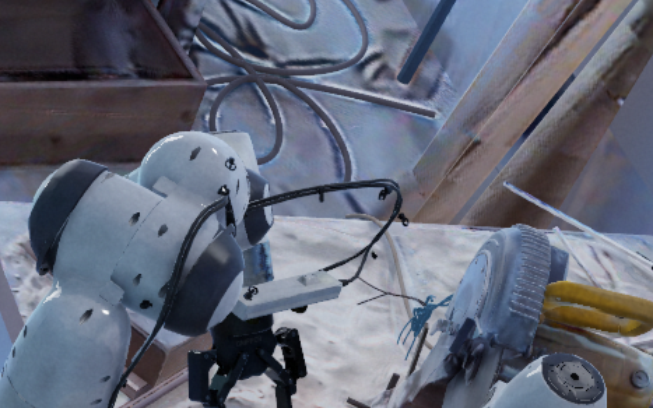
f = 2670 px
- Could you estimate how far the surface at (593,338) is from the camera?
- The distance between the lens and the surface at (593,338) is 313 cm.
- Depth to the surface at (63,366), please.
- In this image, the depth of the surface at (63,366) is roughly 251 cm.
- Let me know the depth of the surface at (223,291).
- The camera sees the surface at (223,291) at a depth of 253 cm.
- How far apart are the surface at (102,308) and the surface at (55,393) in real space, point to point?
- The actual distance between the surface at (102,308) and the surface at (55,393) is close to 9 cm.
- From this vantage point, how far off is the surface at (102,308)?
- The camera sees the surface at (102,308) at a depth of 252 cm.
